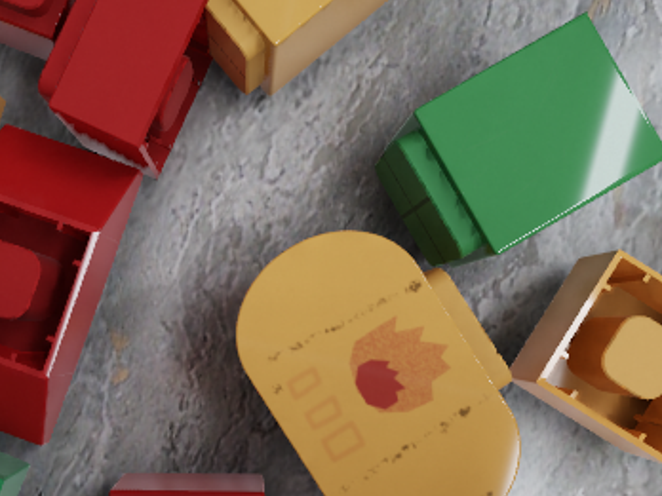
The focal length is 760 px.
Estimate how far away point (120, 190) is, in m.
0.159
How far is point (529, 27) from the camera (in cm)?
17.7
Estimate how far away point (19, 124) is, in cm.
17.7
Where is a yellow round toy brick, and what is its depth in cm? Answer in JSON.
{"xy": [360, 312], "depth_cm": 14.3}
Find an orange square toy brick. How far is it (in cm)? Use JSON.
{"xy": [653, 367], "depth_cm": 15.2}
